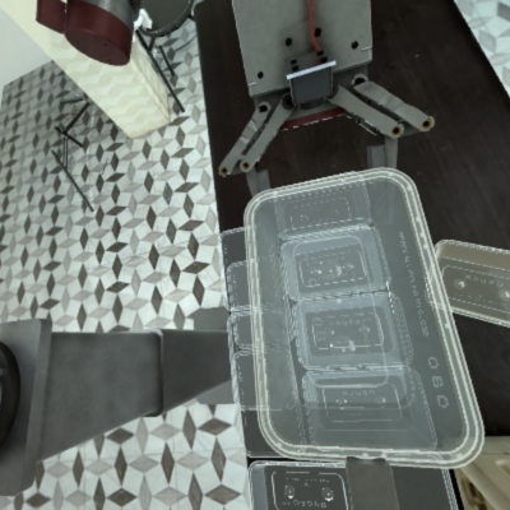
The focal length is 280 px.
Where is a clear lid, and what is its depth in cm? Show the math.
Pixel: (364, 341)
Edge pixels: (321, 178), (377, 457)
Size in pixels = √((377 - 321)² + (457 - 178)²) = 285 px
Actual size ≈ 17.2 cm
Distance = focal length × actual size / size in pixels = 280 × 17.2 / 285 = 16.9 cm
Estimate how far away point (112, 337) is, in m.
0.434
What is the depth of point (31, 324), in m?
0.316
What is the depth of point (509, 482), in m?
0.294
